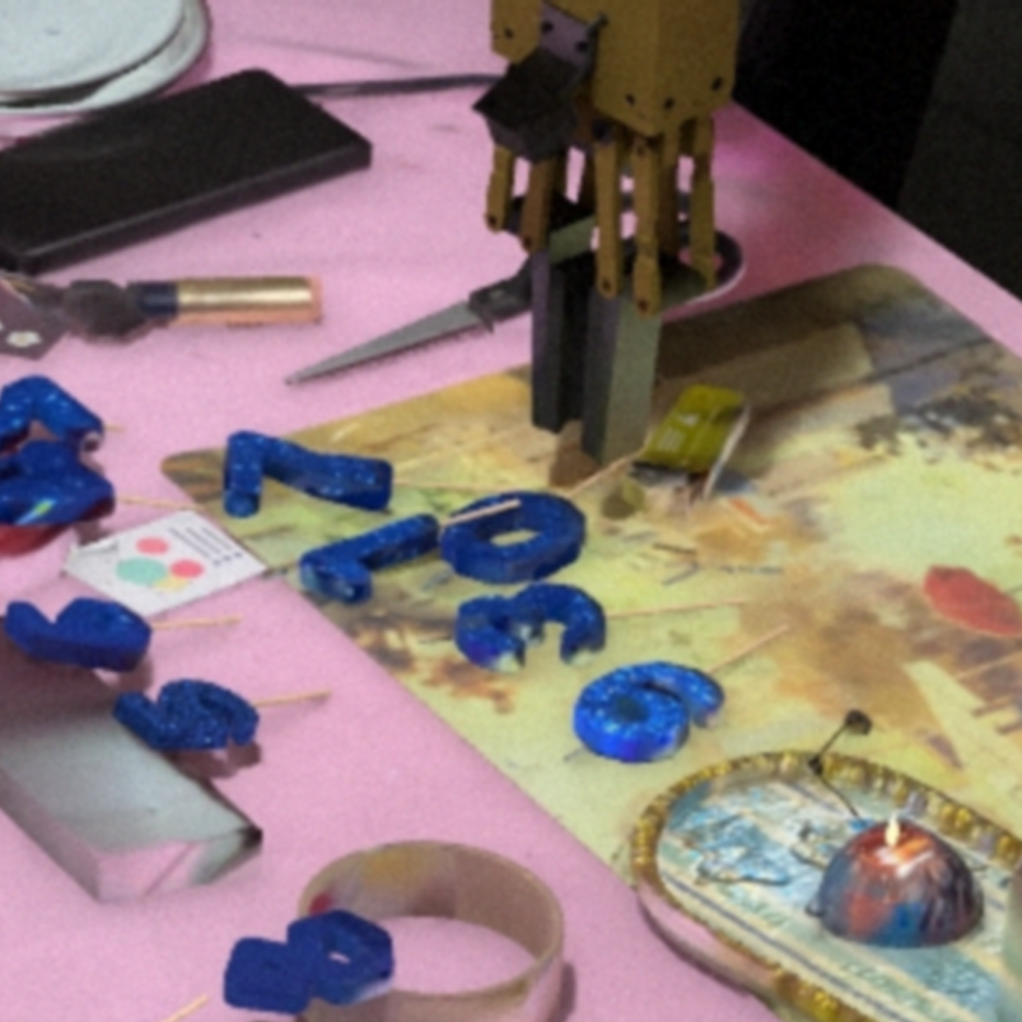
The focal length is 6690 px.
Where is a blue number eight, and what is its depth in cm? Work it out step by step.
Location: (281, 981)
Endpoints: (224, 979), (391, 947)
Size in the image = sqrt((391 - 224)^2 + (979 - 947)^2) = 170 px
Actual size ≈ 5.6 cm
Depth = focal length * actual size / size in the image = 6690 * 5.6 / 170 = 220.4 cm
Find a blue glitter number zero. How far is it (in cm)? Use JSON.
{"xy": [530, 554], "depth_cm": 238.4}
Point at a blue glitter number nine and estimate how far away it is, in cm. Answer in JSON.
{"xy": [610, 722], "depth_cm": 229.5}
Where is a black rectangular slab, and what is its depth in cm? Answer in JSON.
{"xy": [232, 152], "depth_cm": 262.1}
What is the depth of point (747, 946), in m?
2.18
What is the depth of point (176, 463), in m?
2.45
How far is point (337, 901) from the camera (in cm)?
220.0
